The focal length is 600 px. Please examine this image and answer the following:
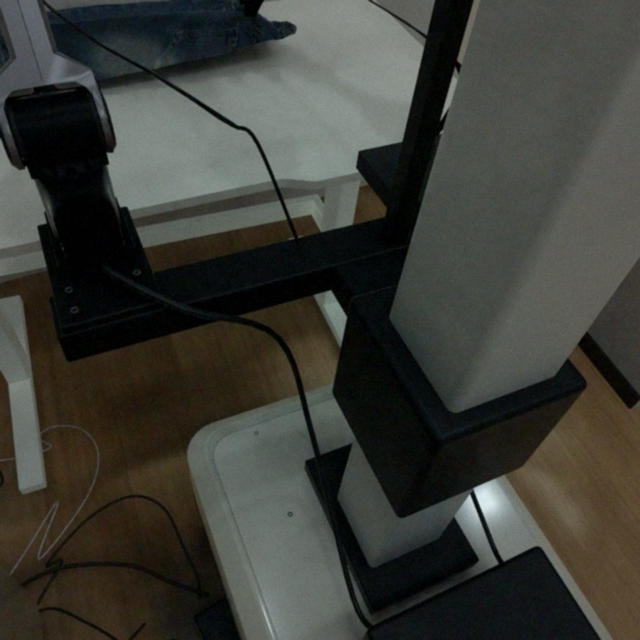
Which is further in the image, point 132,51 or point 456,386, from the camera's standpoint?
point 132,51

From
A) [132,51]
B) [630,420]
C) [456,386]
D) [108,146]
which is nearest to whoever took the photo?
[456,386]

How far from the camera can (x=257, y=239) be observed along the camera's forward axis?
1897 millimetres

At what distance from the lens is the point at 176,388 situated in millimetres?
1527

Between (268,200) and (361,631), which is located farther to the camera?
(268,200)

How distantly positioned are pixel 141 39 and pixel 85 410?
2.893 feet

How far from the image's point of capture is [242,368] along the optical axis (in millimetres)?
1583

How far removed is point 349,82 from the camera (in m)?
1.137

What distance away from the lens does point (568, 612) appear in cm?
72.9

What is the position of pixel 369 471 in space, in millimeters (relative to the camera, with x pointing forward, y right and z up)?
(749, 62, -190)

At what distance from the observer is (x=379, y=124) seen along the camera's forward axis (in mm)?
1056

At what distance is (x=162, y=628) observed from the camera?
118.1 cm

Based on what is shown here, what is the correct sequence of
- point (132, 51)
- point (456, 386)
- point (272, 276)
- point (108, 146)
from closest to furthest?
point (456, 386) → point (108, 146) → point (272, 276) → point (132, 51)

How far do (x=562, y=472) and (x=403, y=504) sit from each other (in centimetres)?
102.9

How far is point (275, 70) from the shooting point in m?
1.139

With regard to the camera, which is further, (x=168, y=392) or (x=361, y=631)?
(x=168, y=392)

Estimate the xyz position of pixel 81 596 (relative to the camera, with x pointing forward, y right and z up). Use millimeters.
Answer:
(1204, -482, -558)

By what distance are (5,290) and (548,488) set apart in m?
1.538

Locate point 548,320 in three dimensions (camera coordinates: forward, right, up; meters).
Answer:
(0.450, 0.172, 0.000)

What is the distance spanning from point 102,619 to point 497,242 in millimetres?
1156

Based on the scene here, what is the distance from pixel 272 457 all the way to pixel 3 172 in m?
0.603

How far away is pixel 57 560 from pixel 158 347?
57.0cm

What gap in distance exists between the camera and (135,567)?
124.1 centimetres
